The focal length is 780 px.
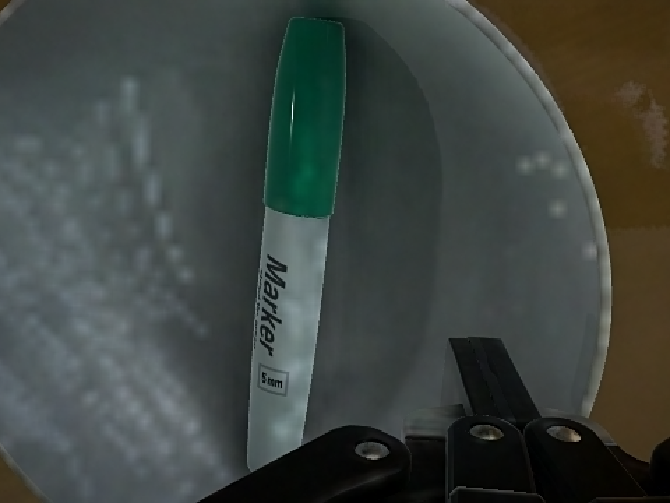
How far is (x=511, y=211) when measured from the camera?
22.3 centimetres

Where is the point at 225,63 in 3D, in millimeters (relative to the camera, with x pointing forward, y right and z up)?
(238, -33, 57)

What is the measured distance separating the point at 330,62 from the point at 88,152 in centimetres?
8.5

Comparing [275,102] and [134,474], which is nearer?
[275,102]

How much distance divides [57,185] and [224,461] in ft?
0.33

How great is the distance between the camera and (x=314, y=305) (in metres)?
0.23

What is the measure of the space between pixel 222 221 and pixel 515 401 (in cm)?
14.6

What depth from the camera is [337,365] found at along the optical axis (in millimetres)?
263

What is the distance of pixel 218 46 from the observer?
233 mm

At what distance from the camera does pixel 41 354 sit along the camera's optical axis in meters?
0.24

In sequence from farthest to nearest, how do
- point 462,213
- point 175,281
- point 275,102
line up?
point 175,281 > point 462,213 > point 275,102

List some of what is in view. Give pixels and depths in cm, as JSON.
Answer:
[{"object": "green marker", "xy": [281, 299], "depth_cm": 22.6}]

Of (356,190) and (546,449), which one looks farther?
(356,190)

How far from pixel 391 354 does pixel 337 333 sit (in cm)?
2.0

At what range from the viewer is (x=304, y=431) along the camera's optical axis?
260 mm

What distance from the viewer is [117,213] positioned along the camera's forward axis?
258mm

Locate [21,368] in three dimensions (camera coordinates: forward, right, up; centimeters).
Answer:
(23.5, -9.3, -3.5)

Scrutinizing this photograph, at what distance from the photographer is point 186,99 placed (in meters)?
0.25
